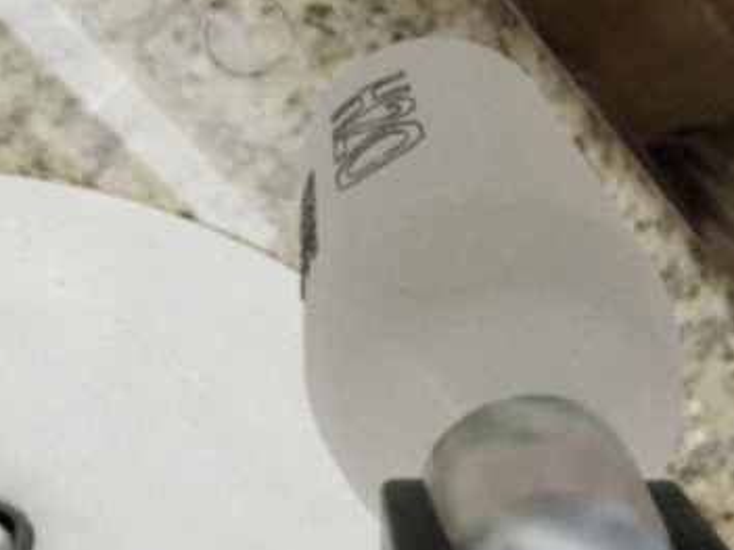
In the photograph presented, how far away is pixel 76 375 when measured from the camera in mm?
554

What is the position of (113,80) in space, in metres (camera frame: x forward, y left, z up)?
(0.340, 0.076, 0.058)

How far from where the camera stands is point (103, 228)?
475 millimetres

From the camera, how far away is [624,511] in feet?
0.460

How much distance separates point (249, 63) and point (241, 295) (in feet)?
0.568

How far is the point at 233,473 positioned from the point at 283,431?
0.045 m

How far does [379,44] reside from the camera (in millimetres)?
339

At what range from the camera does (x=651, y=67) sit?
128.9 centimetres

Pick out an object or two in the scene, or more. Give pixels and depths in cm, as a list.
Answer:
- clear round disc (247, 30): 33.3 cm

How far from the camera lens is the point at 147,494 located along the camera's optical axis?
59.6 centimetres

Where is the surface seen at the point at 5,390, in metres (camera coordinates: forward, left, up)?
(0.561, 0.178, -0.057)

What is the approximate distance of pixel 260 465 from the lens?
22.48 inches

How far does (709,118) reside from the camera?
132.1 centimetres
